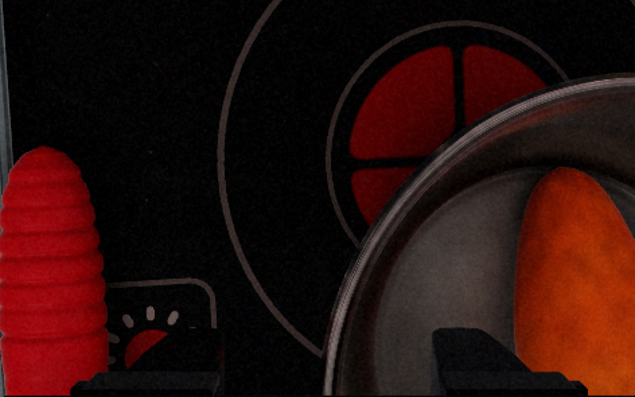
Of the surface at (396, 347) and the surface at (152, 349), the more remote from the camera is the surface at (396, 347).
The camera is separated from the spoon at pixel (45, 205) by 20 cm.
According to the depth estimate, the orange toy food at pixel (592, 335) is 20 cm from the camera.
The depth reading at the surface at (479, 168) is 22 cm.
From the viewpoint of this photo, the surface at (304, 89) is 22 cm away.
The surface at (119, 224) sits 22 cm from the camera.
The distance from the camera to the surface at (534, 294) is 21 cm.
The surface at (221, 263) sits 22 cm from the camera.
